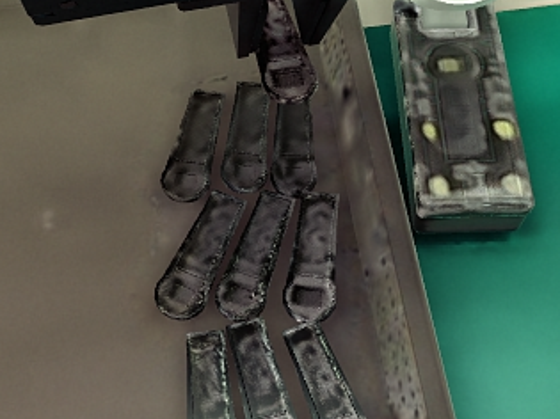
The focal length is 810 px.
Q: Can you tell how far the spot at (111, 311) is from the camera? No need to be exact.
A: Roughly 32 cm.
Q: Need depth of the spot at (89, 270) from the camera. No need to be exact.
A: Depth: 32 cm.
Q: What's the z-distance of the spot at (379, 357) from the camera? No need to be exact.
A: 31 cm from the camera.
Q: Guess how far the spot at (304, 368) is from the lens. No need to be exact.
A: Estimated at 30 cm.
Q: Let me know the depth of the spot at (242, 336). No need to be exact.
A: About 31 cm.
